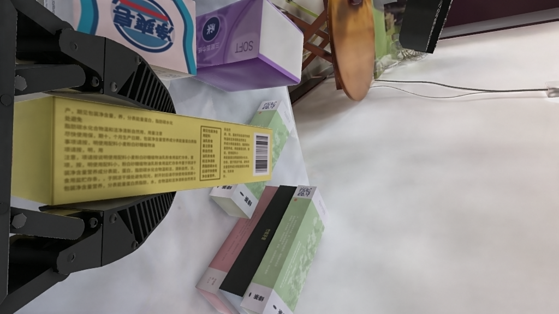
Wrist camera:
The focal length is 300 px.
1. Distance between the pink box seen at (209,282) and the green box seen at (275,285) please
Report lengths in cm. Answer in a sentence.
That's roughly 9.1 cm.
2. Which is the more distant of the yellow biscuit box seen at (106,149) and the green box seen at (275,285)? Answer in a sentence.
I'd go with the green box.
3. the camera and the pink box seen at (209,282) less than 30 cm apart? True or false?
false
